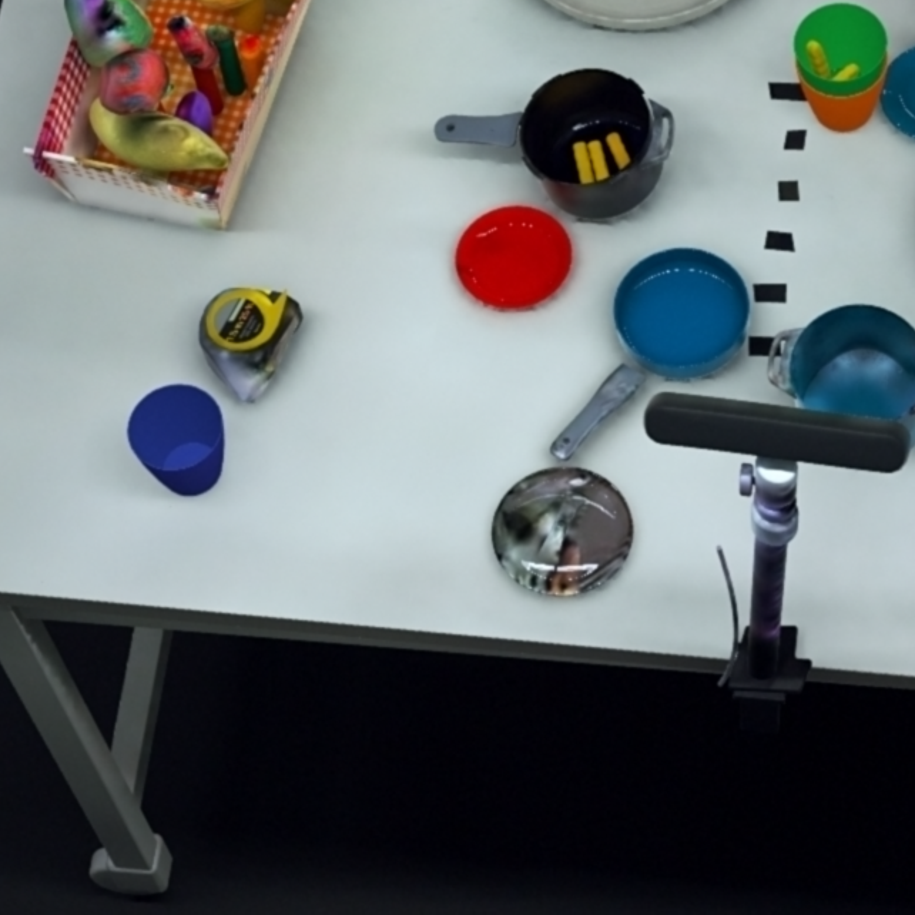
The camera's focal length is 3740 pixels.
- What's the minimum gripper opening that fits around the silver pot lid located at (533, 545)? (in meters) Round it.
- 0.1 m
